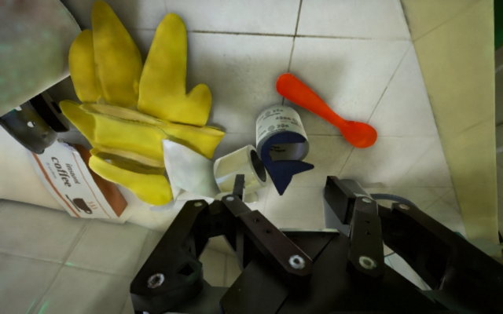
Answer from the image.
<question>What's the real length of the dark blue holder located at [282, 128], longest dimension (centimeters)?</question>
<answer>8.0</answer>
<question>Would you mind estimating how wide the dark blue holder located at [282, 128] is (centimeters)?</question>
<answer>5.2</answer>
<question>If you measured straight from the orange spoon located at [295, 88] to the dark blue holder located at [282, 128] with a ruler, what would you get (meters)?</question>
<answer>0.049</answer>
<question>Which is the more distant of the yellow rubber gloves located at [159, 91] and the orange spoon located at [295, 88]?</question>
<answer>orange spoon</answer>
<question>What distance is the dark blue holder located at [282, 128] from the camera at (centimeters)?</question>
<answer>18.1</answer>
